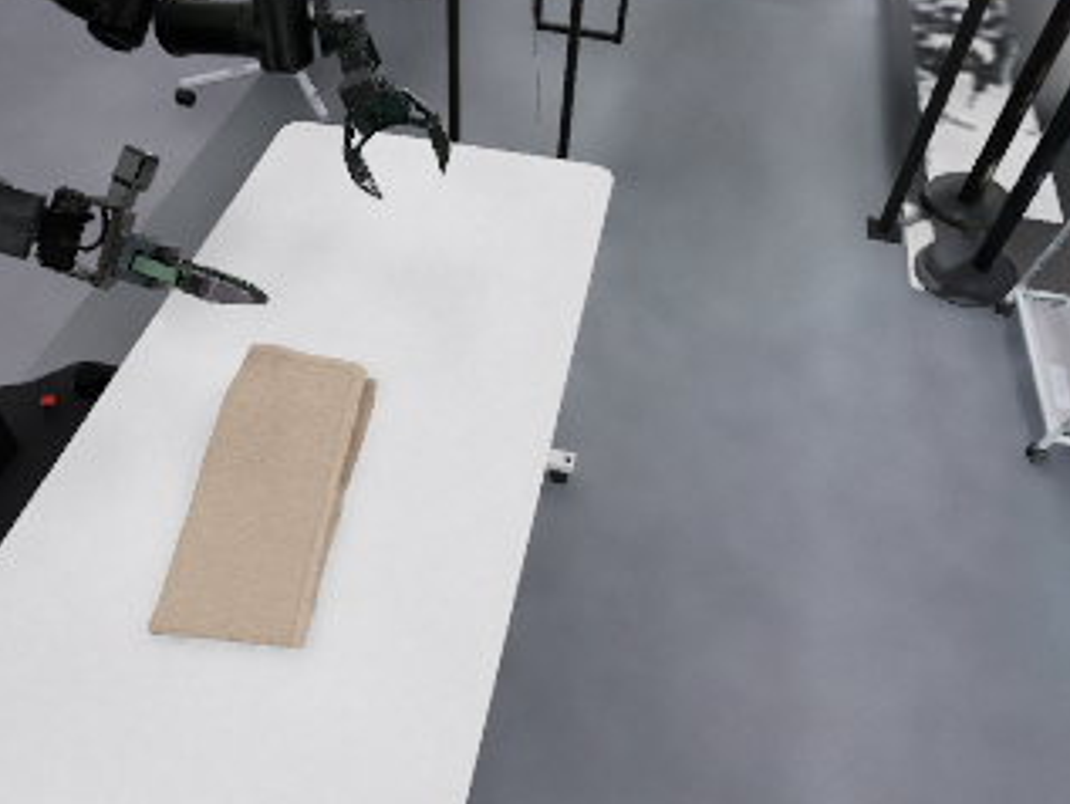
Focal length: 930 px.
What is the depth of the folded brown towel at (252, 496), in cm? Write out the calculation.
True span ~ 17.5 cm
Edges: (195, 480), (336, 521)
Span in pixels = sqrt((336 - 195)**2 + (521 - 480)**2) = 147 px
Depth = focal length * true span / span in pixels = 930 * 17.5 / 147 = 110.7 cm
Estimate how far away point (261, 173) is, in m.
1.54
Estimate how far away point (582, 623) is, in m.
1.90
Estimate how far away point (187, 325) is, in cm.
130.8
